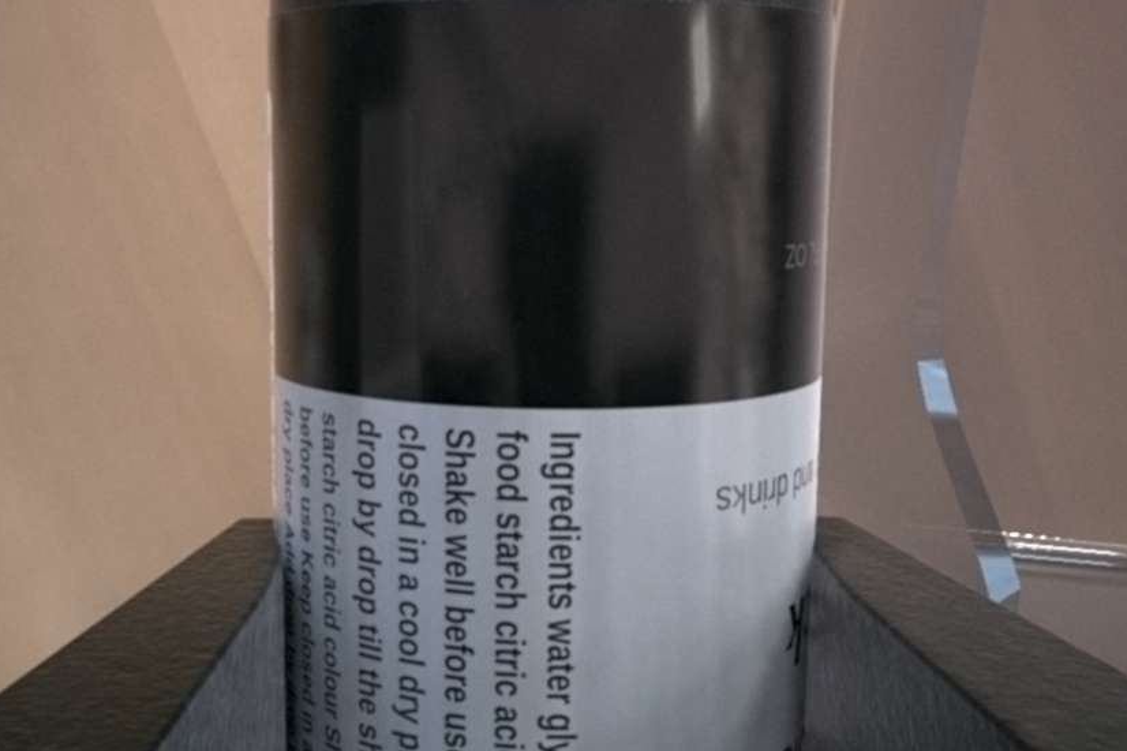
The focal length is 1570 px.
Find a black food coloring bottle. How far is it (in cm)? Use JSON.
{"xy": [606, 463], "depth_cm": 8.6}
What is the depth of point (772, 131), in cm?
8.7
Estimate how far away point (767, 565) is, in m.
0.092
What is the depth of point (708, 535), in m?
0.088
